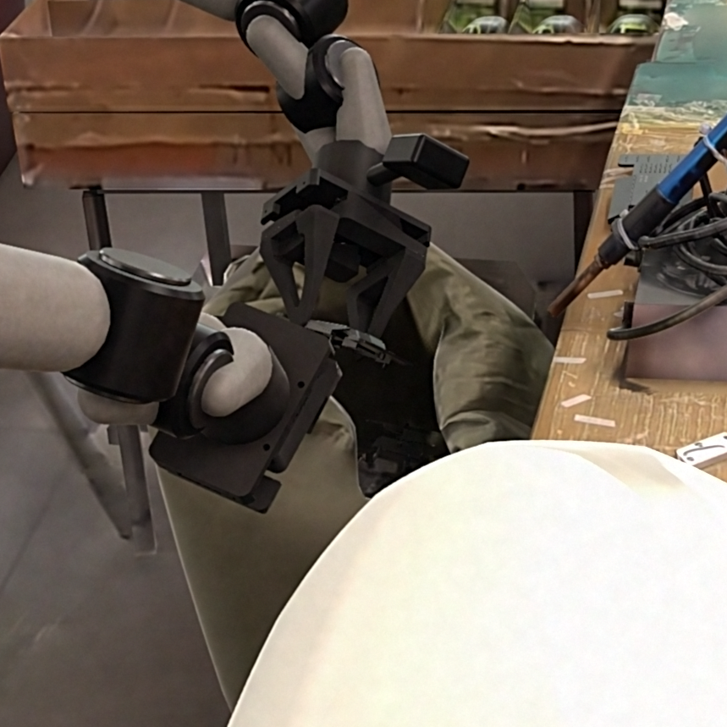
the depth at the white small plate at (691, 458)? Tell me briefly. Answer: Estimated at 1.17 m.
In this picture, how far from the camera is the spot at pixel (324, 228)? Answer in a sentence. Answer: It's about 1.50 m away.
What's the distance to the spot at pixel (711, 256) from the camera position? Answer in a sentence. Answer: I'd say 1.27 m.
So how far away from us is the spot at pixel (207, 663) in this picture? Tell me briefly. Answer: Maybe 2.30 m.
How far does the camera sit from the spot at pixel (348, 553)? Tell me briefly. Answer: Around 0.78 m.
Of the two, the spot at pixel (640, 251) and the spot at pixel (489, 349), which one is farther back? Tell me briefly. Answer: Farther: the spot at pixel (489, 349)
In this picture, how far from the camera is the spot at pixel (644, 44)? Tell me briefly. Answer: Maybe 2.10 m.
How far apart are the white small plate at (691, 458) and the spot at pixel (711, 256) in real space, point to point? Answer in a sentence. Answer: My estimate is 0.15 m.
